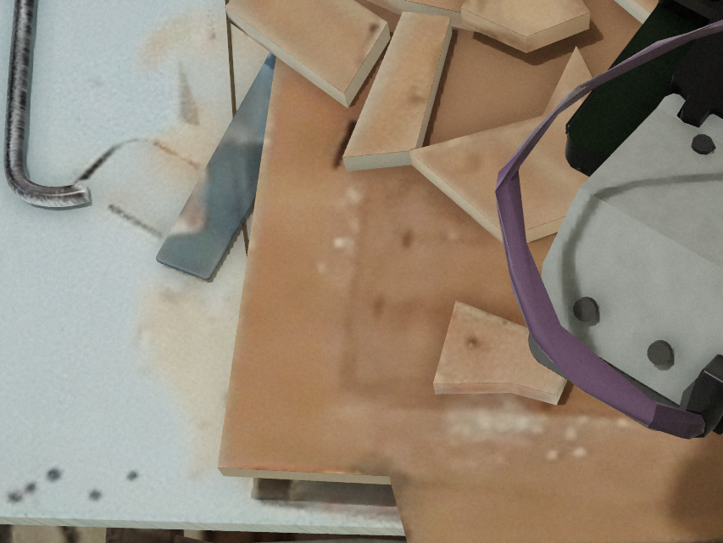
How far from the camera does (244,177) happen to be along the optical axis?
709mm

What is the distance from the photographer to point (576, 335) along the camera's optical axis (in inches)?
17.39

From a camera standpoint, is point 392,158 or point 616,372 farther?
point 392,158

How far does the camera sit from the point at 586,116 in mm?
484

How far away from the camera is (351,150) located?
0.648 meters

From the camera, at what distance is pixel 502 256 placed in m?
0.644

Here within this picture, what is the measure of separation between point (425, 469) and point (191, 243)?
0.455 feet

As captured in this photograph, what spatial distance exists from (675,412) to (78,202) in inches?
14.25

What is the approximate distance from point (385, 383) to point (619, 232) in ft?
0.700

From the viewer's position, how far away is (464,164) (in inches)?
25.30

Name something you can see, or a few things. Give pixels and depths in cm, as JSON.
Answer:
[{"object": "plywood offcut", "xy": [389, 109], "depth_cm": 65.2}, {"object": "hex key", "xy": [31, 188], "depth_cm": 71.0}, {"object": "light-brown offcut", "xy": [497, 343], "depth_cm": 62.0}]

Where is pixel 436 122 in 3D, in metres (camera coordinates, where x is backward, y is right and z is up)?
(-0.663, 0.027, 0.053)

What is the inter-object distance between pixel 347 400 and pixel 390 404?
14 mm

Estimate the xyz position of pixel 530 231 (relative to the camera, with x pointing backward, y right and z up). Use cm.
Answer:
(-63.5, 5.7, 1.4)

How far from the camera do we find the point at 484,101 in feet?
2.177

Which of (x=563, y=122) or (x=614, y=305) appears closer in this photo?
(x=614, y=305)

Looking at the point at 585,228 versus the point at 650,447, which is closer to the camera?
the point at 585,228

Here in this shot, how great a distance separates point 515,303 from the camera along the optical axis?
638mm
